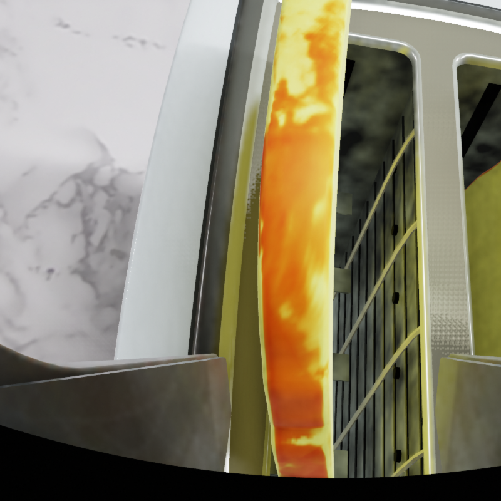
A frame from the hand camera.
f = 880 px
1. By how much should the gripper move forward to bring its tips level with the spot at pixel (x=433, y=186)? No need to be exact.
About 3in.
2. Is the spot at pixel (x=433, y=186) left or right of the robot hand?
Right.
3. In this image, how far are the gripper's fingertips from the yellow toast slice at (x=300, y=57)? No need to be exact.
About 2in.
